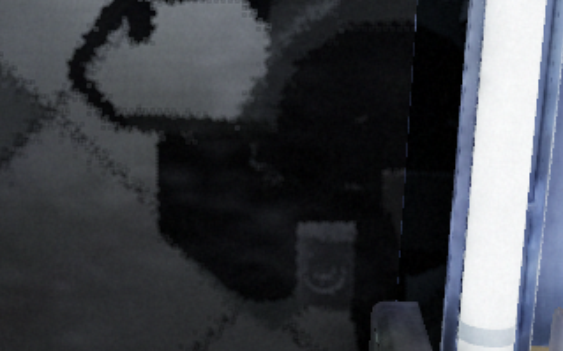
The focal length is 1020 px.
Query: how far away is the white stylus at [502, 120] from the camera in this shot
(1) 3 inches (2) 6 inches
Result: (2) 6 inches
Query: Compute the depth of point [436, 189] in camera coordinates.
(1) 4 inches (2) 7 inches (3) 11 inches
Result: (2) 7 inches
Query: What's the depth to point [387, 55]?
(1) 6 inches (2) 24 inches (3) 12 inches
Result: (1) 6 inches
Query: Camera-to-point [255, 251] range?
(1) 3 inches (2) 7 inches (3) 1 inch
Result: (2) 7 inches
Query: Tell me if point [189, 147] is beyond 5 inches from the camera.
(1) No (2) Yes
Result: (2) Yes
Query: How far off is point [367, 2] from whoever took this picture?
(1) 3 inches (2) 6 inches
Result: (2) 6 inches
